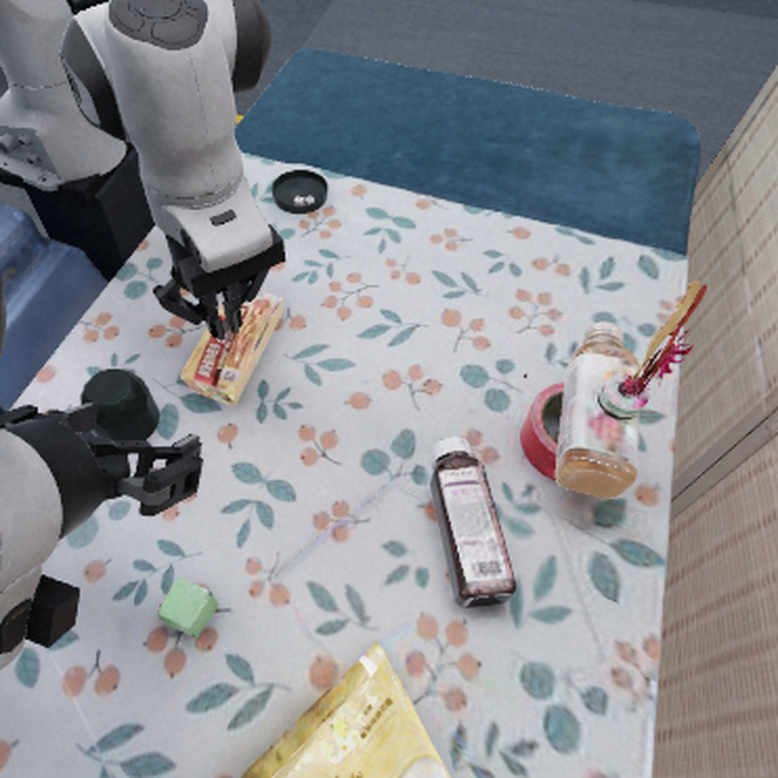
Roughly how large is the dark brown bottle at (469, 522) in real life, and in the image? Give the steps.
True size: about 14.8 cm
Edges: (454, 451), (488, 606)
Size in pixels = sqrt((488 - 454)^2 + (606 - 451)^2) = 159 px
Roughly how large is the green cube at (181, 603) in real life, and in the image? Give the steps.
True size: about 4.7 cm
Edges: (166, 595), (209, 619)
Size in pixels = sqrt((209 - 166)^2 + (619 - 595)^2) = 49 px
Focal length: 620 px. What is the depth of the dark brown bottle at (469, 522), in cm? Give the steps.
Distance = focal length * true size / size in pixels = 620 * 14.8 / 159 = 57.7 cm
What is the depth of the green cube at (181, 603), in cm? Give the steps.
Distance = focal length * true size / size in pixels = 620 * 4.7 / 49 = 59.5 cm
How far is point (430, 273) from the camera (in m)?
0.825
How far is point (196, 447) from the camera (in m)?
0.469
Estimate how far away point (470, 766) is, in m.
0.510
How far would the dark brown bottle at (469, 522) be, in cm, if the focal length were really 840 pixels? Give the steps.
Distance = focal length * true size / size in pixels = 840 * 14.8 / 159 = 78.2 cm
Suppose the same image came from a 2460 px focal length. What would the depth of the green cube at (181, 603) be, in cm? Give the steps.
Distance = focal length * true size / size in pixels = 2460 * 4.7 / 49 = 236.0 cm
